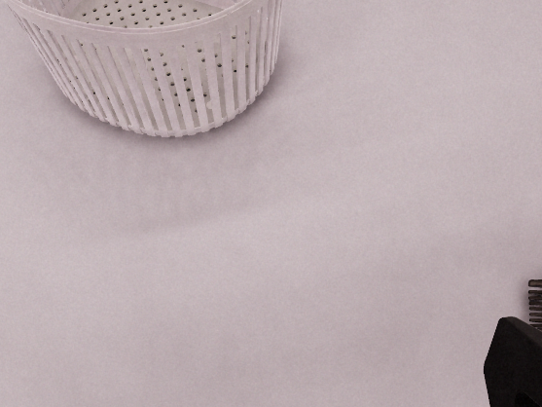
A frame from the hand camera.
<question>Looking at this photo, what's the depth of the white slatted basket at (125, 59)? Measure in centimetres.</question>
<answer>Roughly 23.5 cm from the viewpoint.</answer>
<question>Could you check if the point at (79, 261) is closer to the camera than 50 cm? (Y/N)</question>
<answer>Y.</answer>
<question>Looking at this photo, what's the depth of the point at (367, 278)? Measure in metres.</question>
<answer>Roughly 0.281 m.</answer>
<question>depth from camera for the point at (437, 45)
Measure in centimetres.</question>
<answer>It's 32.4 cm away.</answer>
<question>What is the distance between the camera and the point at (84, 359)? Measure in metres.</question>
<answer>The camera is 0.268 m from the point at (84, 359).</answer>
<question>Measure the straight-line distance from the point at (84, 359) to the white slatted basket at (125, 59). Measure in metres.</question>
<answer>They're about 0.136 m apart.</answer>
